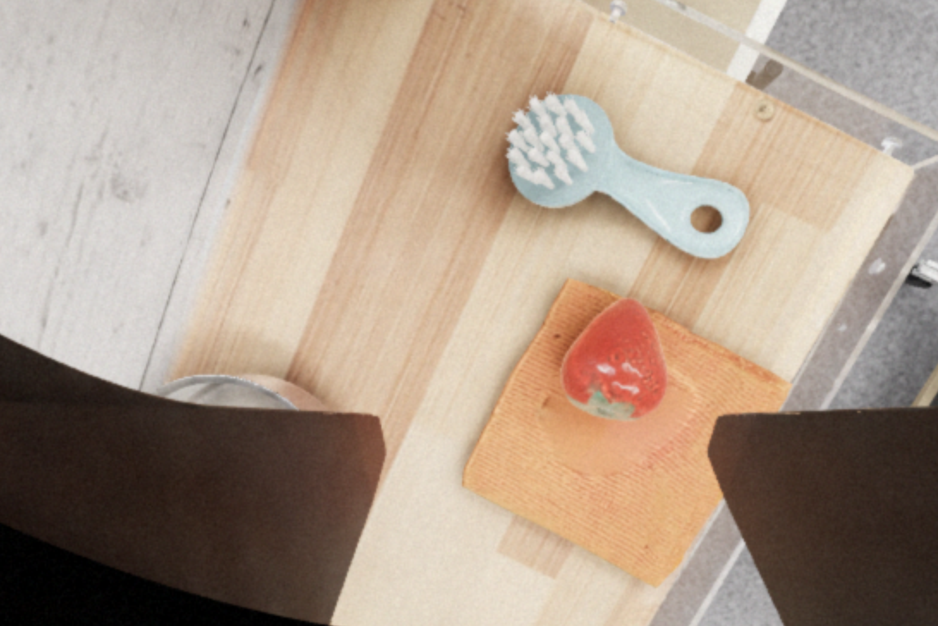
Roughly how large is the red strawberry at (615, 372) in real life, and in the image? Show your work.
Physical size: about 4.0 cm
Edges: (579, 409), (657, 331)
Size in pixels = sqrt((657 - 579)^2 + (409 - 331)^2) = 110 px
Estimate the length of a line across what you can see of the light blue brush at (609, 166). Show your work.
Physical size: about 9.9 cm
Edges: (505, 132), (748, 211)
Size in pixels = sqrt((748 - 505)^2 + (211 - 132)^2) = 256 px
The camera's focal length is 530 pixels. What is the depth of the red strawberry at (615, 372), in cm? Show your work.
Depth = focal length * physical size / size in pixels = 530 * 4.0 / 110 = 19.3 cm
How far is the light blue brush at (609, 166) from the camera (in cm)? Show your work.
Depth = focal length * physical size / size in pixels = 530 * 9.9 / 256 = 20.5 cm
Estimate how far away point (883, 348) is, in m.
0.797
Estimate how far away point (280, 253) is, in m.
0.230
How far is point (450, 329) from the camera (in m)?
0.231
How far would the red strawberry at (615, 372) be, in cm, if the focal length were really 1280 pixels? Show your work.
Depth = focal length * physical size / size in pixels = 1280 * 4.0 / 110 = 46.5 cm
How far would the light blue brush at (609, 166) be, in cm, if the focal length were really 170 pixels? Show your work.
Depth = focal length * physical size / size in pixels = 170 * 9.9 / 256 = 6.6 cm
